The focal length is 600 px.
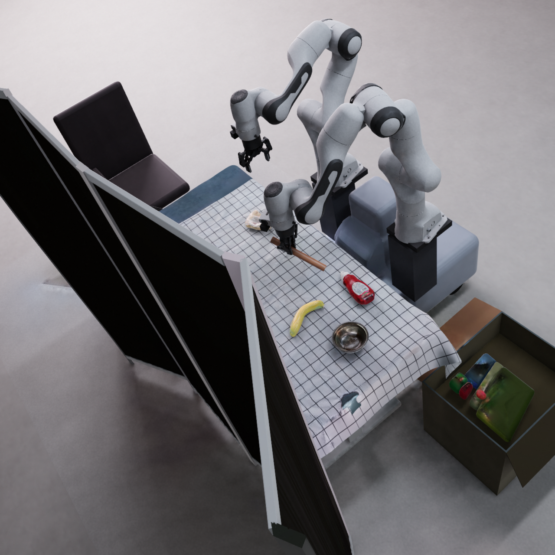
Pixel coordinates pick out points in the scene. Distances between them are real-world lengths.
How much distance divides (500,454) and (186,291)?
1.37 metres

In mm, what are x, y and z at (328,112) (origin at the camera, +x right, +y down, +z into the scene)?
(204, -664, 2411)

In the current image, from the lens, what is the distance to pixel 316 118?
2.45m

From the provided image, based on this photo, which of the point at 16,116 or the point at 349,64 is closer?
the point at 16,116

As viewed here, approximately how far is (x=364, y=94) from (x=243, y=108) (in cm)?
47.4

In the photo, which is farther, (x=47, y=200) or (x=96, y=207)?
(x=47, y=200)

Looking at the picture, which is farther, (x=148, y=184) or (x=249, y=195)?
(x=148, y=184)

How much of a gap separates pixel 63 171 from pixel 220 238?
99.5 centimetres

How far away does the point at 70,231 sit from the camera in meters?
2.29

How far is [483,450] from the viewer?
227.8 cm

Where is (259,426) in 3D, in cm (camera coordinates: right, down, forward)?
(-2.7, 22.4, 90.0)

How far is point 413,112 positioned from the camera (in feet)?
6.44

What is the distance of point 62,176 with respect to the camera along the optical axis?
1.87 metres

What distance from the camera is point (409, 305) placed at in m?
2.25

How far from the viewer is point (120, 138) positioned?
340.3cm

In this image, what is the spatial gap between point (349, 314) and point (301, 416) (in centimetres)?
75.3

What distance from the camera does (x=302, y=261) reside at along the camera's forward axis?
249.4cm

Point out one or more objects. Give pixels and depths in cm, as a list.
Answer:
- metal bowl [344, 337]: 220.7 cm
- red bottle [357, 287]: 228.6 cm
- folding screen [142, 269]: 168.3 cm
- yellow banana [301, 313]: 229.4 cm
